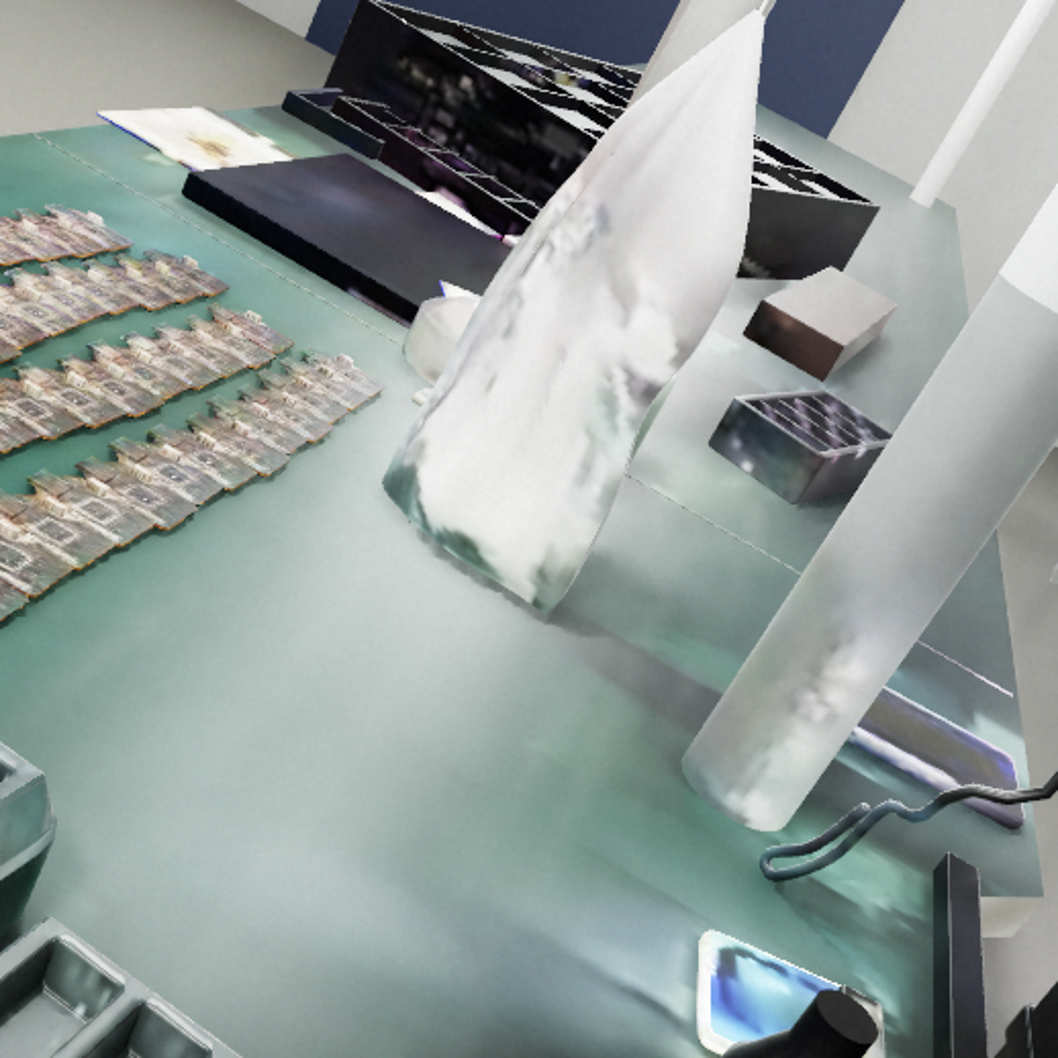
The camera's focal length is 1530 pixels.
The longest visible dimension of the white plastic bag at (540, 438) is 33.6 centimetres.
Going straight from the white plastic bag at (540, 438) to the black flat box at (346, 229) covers 54.8 centimetres.
